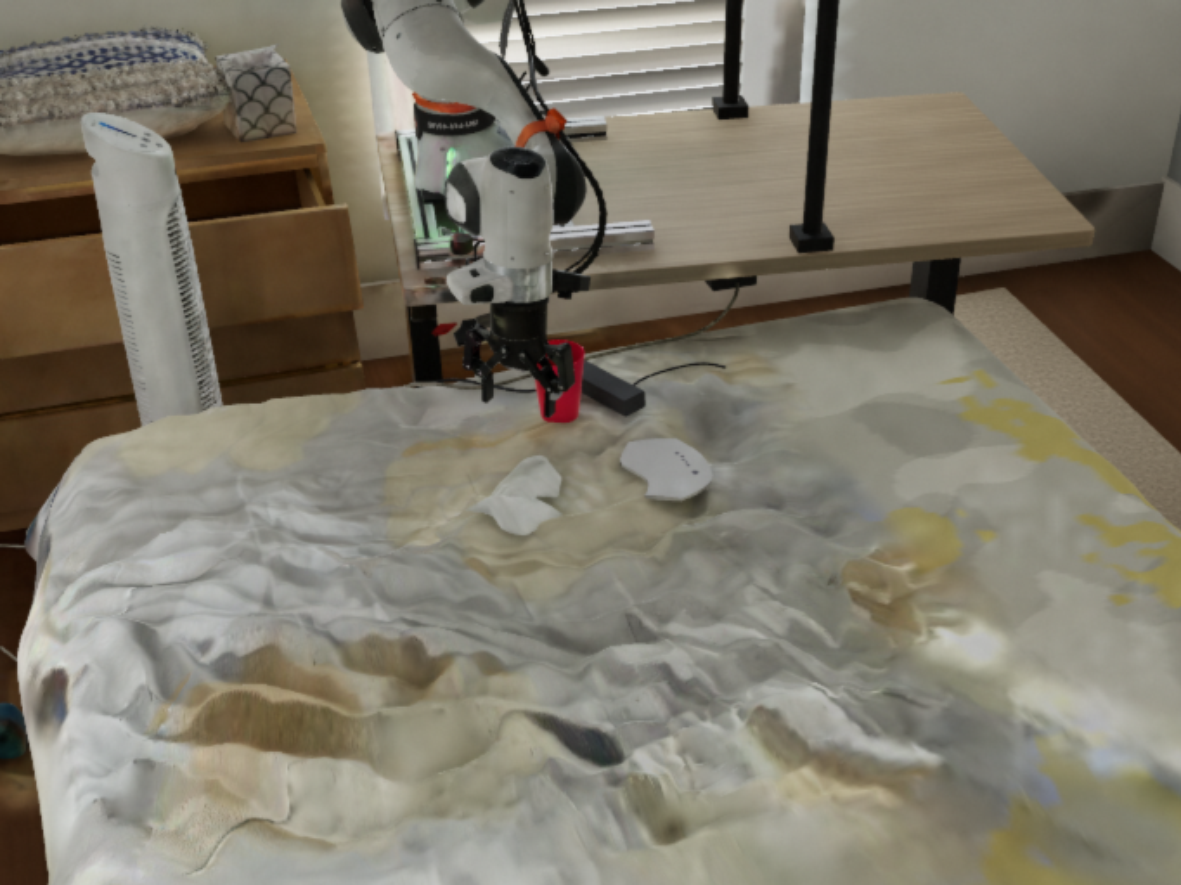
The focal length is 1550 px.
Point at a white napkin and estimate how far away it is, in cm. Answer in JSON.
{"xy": [535, 477], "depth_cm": 212.6}
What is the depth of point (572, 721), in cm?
177.1
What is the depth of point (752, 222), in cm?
263.1
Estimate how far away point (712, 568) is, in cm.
202.0
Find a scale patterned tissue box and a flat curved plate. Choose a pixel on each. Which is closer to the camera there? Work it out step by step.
Scale patterned tissue box: at (269, 115), depth ≈ 290.9 cm
Flat curved plate: at (676, 471), depth ≈ 217.5 cm
Depths: 217.5 < 290.9
Closer: flat curved plate
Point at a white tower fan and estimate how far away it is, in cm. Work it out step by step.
Position in the image: (148, 222)
Opposite edges: (109, 270), (193, 253)
Apparent size = √((193 - 109)² + (270 - 253)²) = 86 px
True size ≈ 13.4 cm
Depth = focal length × true size / apparent size = 1550 × 13.4 / 86 = 241.5 cm
